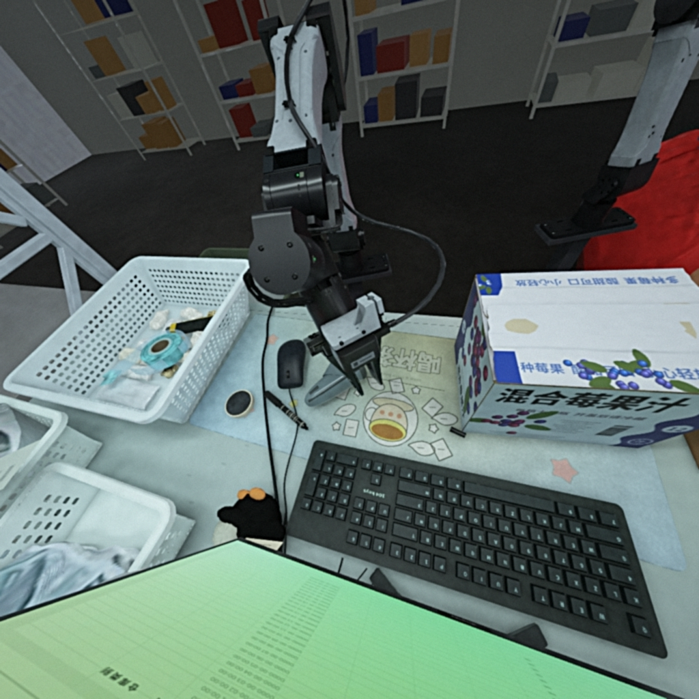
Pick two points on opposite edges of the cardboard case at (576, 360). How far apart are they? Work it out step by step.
True span ≈ 25.2 cm
Endpoints: (576, 271), (576, 442)
Span in pixels = 442 - 271 = 171 px
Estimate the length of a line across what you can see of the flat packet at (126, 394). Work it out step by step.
True span ≈ 6.3 cm
Endpoints: (124, 404), (131, 378)
Span in pixels = sqrt((131 - 124)^2 + (404 - 378)^2) = 27 px
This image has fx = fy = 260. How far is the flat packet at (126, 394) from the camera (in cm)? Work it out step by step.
Depth = focal length * true span / span in pixels = 260 * 6.3 / 27 = 60.7 cm
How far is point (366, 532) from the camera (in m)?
0.371
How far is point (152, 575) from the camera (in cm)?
20.5
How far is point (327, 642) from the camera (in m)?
0.179
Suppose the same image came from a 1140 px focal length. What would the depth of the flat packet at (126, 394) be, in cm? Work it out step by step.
Depth = focal length * true span / span in pixels = 1140 * 6.3 / 27 = 266.0 cm
